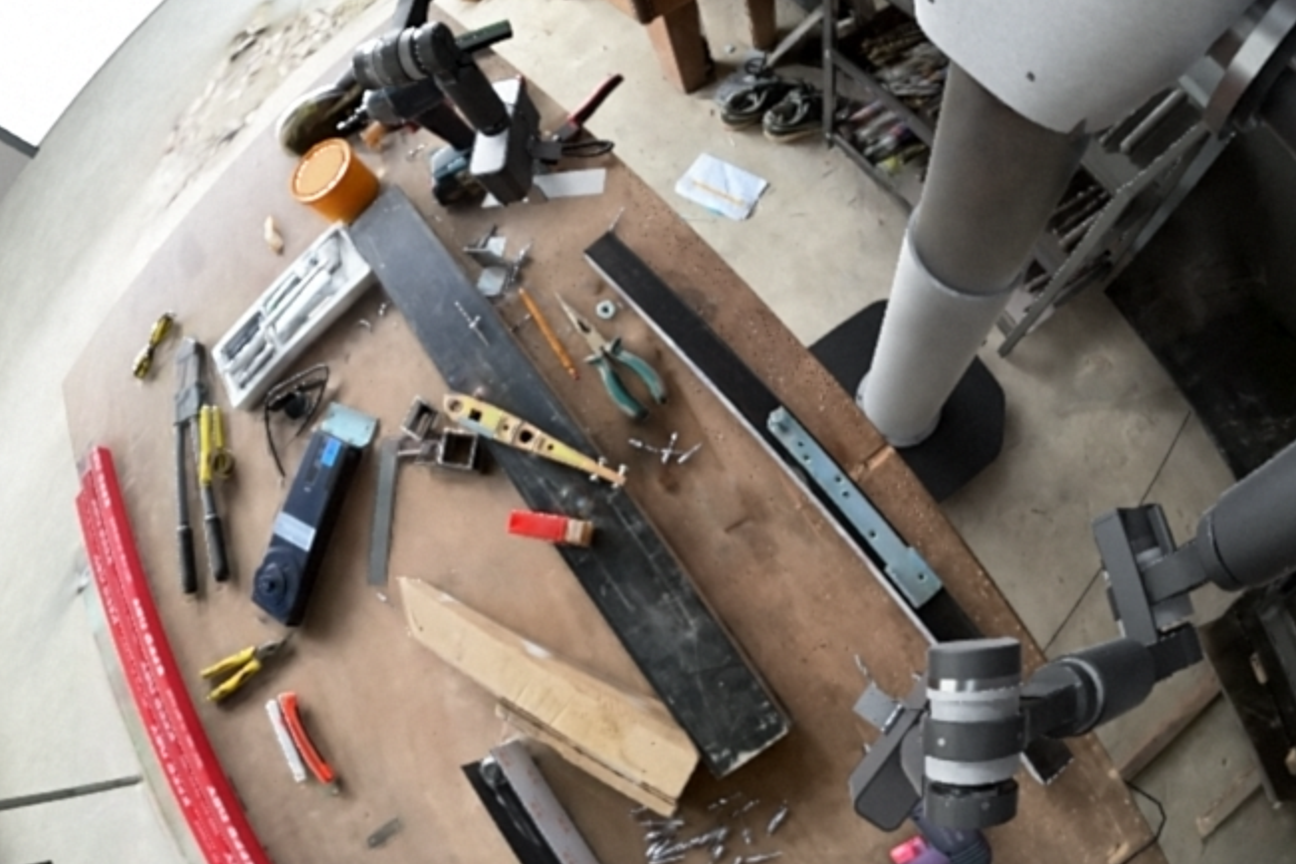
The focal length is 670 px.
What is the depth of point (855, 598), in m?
0.73
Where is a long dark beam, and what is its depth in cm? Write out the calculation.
Pixel: (689, 640)
Opposite edges: (551, 458), (755, 754)
Apparent size = √((755 − 551)² + (754 − 458)²) = 359 px
True size ≈ 41.6 cm
Distance from the camera = focal length × true size / apparent size = 670 × 41.6 / 359 = 77.6 cm
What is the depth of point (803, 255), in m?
1.70
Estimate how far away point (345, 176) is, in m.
0.93
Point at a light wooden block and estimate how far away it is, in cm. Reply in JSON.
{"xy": [649, 767], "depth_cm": 70.5}
